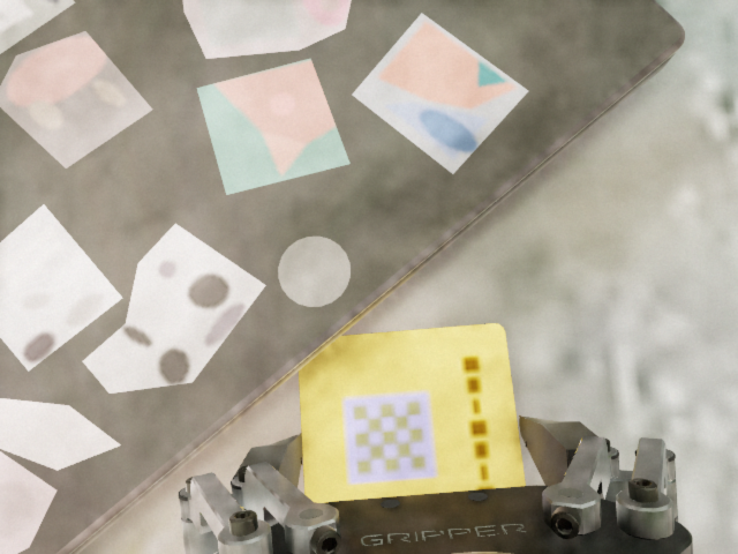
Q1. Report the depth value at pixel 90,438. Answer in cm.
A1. 19.9cm

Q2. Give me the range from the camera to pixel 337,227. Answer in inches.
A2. 8.4in

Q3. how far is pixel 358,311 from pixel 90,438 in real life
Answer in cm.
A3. 10.0cm

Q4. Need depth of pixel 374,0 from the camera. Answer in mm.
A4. 234mm

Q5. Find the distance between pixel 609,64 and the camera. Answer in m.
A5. 0.228m

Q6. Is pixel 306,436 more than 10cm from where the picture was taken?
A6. Yes

